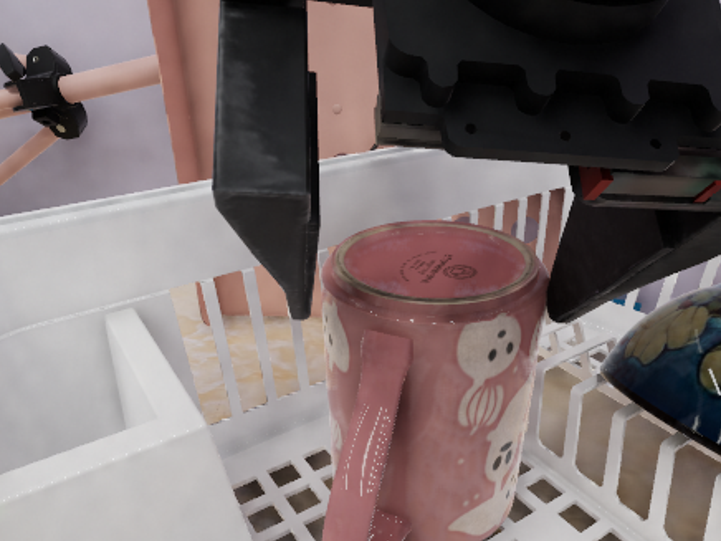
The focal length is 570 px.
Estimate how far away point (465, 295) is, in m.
0.19
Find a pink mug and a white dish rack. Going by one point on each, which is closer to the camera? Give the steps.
Pink mug: at (450, 310), depth ≈ 18.3 cm
White dish rack: at (2, 402), depth ≈ 22.3 cm
Depths: 18.3 < 22.3
Closer to the camera: pink mug
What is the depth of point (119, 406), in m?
0.26
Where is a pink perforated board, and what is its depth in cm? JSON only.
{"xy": [184, 12], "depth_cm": 35.7}
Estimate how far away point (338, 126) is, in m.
0.38
